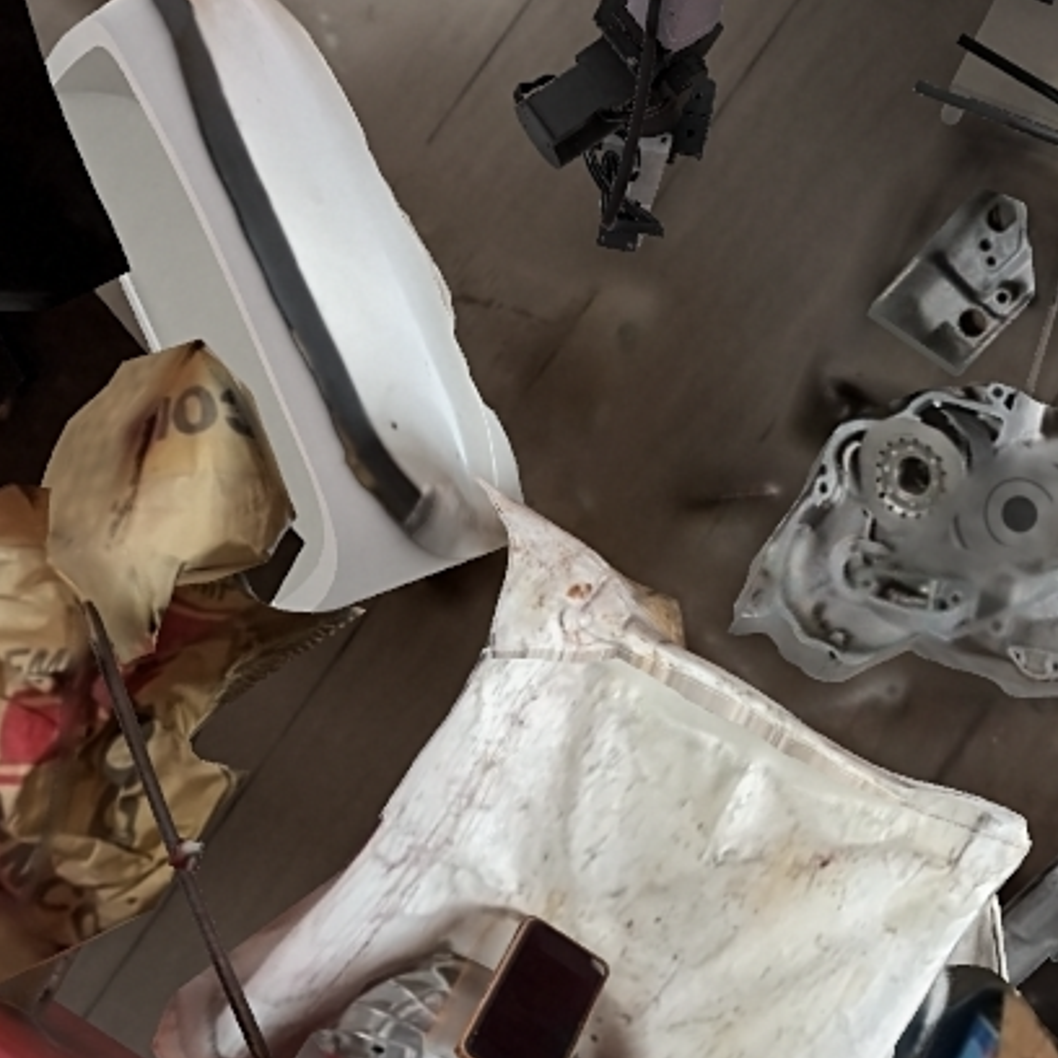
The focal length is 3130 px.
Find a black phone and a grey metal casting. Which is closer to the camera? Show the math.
Black phone: at (527, 1017), depth ~ 197.4 cm
Grey metal casting: at (952, 304), depth ~ 245.0 cm
Compare the depths: 197.4 < 245.0
Answer: black phone
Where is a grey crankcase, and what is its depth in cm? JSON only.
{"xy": [952, 551], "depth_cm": 237.1}
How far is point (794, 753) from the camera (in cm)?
201.5
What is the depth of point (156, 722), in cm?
215.4
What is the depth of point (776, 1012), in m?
2.012
